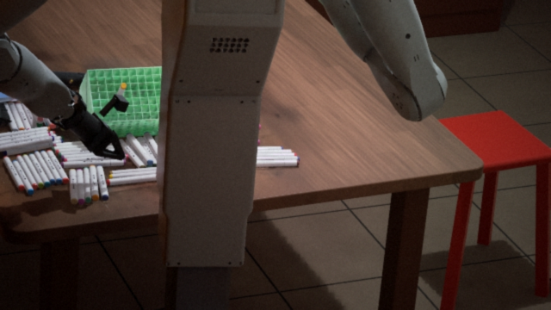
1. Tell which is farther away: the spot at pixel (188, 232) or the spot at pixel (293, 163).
the spot at pixel (293, 163)
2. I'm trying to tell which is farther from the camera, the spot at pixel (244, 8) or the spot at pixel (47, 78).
the spot at pixel (47, 78)
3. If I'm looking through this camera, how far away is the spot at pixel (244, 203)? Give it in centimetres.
~387 centimeters
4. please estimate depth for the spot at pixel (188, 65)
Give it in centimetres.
~362 centimeters
